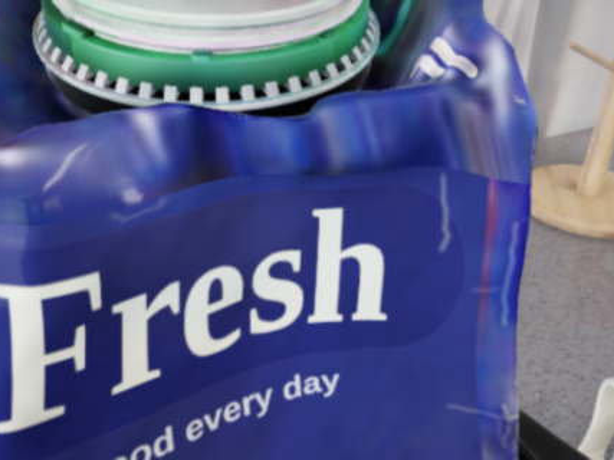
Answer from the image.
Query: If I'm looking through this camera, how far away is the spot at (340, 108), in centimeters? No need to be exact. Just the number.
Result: 5
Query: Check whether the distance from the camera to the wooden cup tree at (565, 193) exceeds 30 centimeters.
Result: Yes
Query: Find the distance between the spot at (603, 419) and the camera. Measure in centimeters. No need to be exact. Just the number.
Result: 32
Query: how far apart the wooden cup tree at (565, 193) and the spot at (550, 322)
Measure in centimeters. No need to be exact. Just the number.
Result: 19
